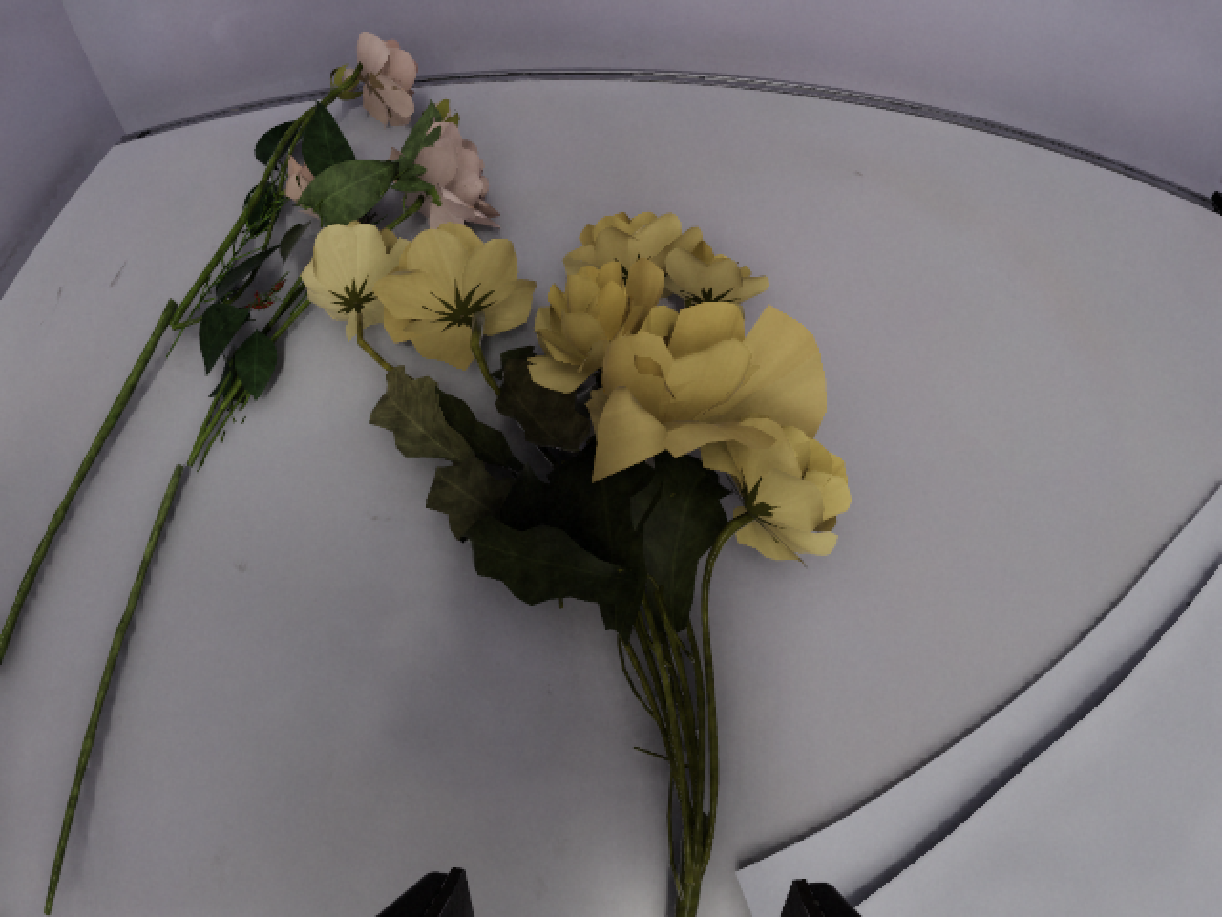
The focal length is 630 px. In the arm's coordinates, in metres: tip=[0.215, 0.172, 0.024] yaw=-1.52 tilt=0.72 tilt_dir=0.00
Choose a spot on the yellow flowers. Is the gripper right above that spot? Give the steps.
Yellow flowers: at (611, 319)
Spot straight below the gripper: (616, 839)
Offset right in the picture ≈ -0.008 m
Offset up in the picture ≈ 0.168 m
Picture right, in the arm's axes = (cos(yaw), sin(yaw)) = (cos(-1.52), sin(-1.52)) = (0.051, -0.999)
Picture up, in the arm's axes = (-sin(yaw), cos(yaw)) = (0.999, 0.051)
Move = offset right × picture right + offset up × picture up = -0.008 × (0.051, -0.999) + 0.168 × (0.999, 0.051) = (0.167, 0.017) m
Goal = tip + move = (0.215, 0.172) + (0.167, 0.017) = (0.382, 0.189) m
Length of the move = √(0.167² + 0.017²) = 0.168 m
Lined up (within 0.02 m)? 0.168 ≥ 0.02, so no
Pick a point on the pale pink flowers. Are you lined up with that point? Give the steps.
Pale pink flowers: at (422, 170)
Spot straight below the gripper: (616, 839)
Offset right in the picture ≈ -0.110 m
Offset up in the picture ≈ 0.288 m
Picture right, in the arm's axes = (cos(yaw), sin(yaw)) = (cos(-1.52), sin(-1.52)) = (0.051, -0.999)
Picture up, in the arm's axes = (-sin(yaw), cos(yaw)) = (0.999, 0.051)
Move = offset right × picture right + offset up × picture up = -0.110 × (0.051, -0.999) + 0.288 × (0.999, 0.051) = (0.282, 0.125) m
Goal = tip + move = (0.215, 0.172) + (0.282, 0.125) = (0.497, 0.297) m
Length of the move = √(0.282² + 0.125²) = 0.308 m
Lined up (within 0.02 m)? 0.308 ≥ 0.02, so no
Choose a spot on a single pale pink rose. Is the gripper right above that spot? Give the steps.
Single pale pink rose: at (273, 146)
Spot straight below the gripper: (616, 839)
Offset right in the picture ≈ -0.236 m
Offset up in the picture ≈ 0.355 m
Picture right, in the arm's axes = (cos(yaw), sin(yaw)) = (cos(-1.52), sin(-1.52)) = (0.051, -0.999)
Picture up, in the arm's axes = (-sin(yaw), cos(yaw)) = (0.999, 0.051)
Move = offset right × picture right + offset up × picture up = -0.236 × (0.051, -0.999) + 0.355 × (0.999, 0.051) = (0.343, 0.254) m
Goal = tip + move = (0.215, 0.172) + (0.343, 0.254) = (0.558, 0.426) m
Length of the move = √(0.343² + 0.254²) = 0.427 m
Lined up (within 0.02 m)? 0.427 ≥ 0.02, so no
